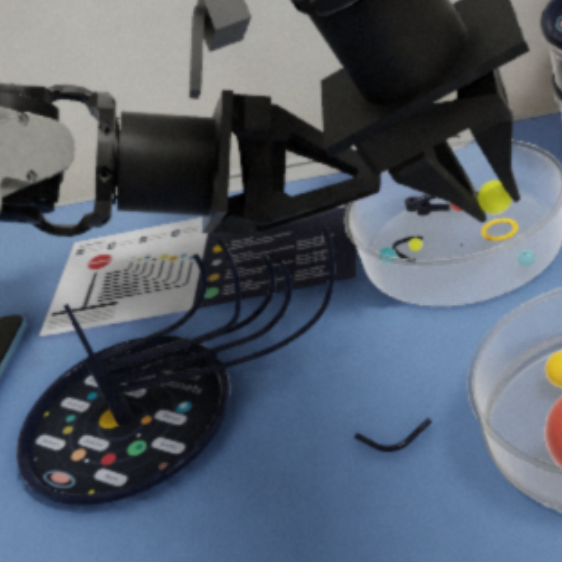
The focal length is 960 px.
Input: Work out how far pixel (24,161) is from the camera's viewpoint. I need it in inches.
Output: The camera depth at pixel (24,161) is 19.8 inches.
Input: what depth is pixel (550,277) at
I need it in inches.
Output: The camera's distance to pixel (550,277) comes out to 20.9 inches.
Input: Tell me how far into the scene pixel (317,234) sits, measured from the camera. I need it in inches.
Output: Pixel (317,234) sits 24.5 inches from the camera.
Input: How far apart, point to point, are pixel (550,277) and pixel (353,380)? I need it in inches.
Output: The actual distance between pixel (550,277) and pixel (353,380) is close to 4.8 inches.
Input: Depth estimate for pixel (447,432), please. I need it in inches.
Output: Along the camera's viewing axis, pixel (447,432) is 18.1 inches out.
